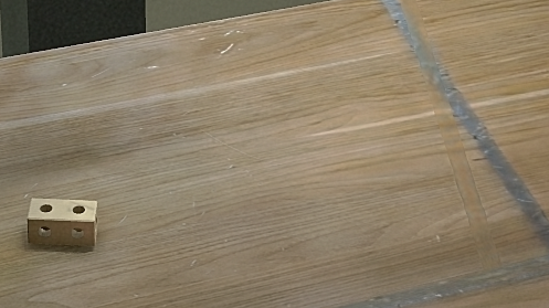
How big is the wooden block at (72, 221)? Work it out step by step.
Actual span: about 6.3 cm
Edge pixels: (27, 220), (98, 223)
Span in the image = sqrt((98 - 27)^2 + (223 - 220)^2) = 71 px
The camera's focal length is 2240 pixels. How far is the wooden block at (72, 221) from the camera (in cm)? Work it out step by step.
Distance = focal length * actual span / span in the image = 2240 * 6.3 / 71 = 198.8 cm
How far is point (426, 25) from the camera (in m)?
2.329
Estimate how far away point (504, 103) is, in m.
2.218
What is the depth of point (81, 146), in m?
2.150
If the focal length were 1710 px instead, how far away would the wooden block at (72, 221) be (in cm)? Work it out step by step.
Distance = focal length * actual span / span in the image = 1710 * 6.3 / 71 = 151.7 cm
